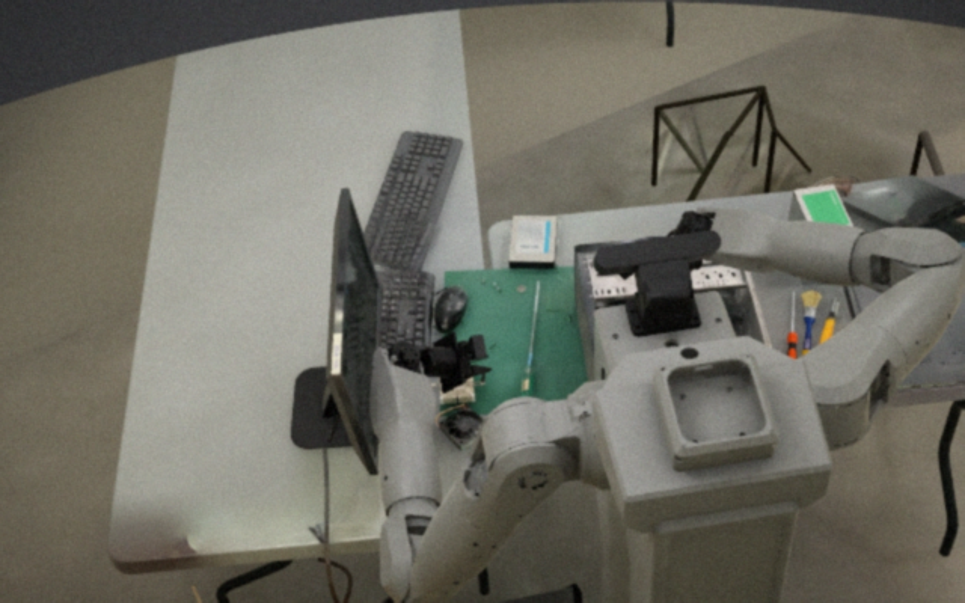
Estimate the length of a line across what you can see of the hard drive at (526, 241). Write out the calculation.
Physical size ~ 10.0 cm
Edge pixels: (511, 241), (556, 242)
Size in the image = sqrt((556 - 511)**2 + (242 - 241)**2) = 45 px
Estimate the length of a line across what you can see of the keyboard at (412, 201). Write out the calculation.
Physical size ~ 15.0 cm
Edge pixels: (380, 191), (440, 210)
Size in the image = sqrt((440 - 380)**2 + (210 - 191)**2) = 63 px
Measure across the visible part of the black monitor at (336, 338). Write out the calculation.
Physical size ~ 50.0 cm
Edge pixels: (334, 447), (340, 194)
Size in the image = sqrt((340 - 334)**2 + (447 - 194)**2) = 253 px
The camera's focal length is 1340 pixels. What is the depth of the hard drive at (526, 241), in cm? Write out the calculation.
Depth = focal length * physical size / size in the image = 1340 * 10.0 / 45 = 297.8 cm
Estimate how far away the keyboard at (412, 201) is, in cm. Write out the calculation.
Depth = focal length * physical size / size in the image = 1340 * 15.0 / 63 = 319.0 cm
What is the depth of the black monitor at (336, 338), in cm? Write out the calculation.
Depth = focal length * physical size / size in the image = 1340 * 50.0 / 253 = 264.8 cm
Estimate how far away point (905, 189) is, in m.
3.02
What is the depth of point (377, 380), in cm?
243.0
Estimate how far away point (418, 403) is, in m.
2.38
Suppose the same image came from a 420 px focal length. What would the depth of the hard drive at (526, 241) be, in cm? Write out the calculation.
Depth = focal length * physical size / size in the image = 420 * 10.0 / 45 = 93.3 cm
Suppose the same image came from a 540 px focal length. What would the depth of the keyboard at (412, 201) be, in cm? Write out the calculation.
Depth = focal length * physical size / size in the image = 540 * 15.0 / 63 = 128.6 cm
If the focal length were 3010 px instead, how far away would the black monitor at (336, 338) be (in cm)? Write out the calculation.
Depth = focal length * physical size / size in the image = 3010 * 50.0 / 253 = 594.9 cm
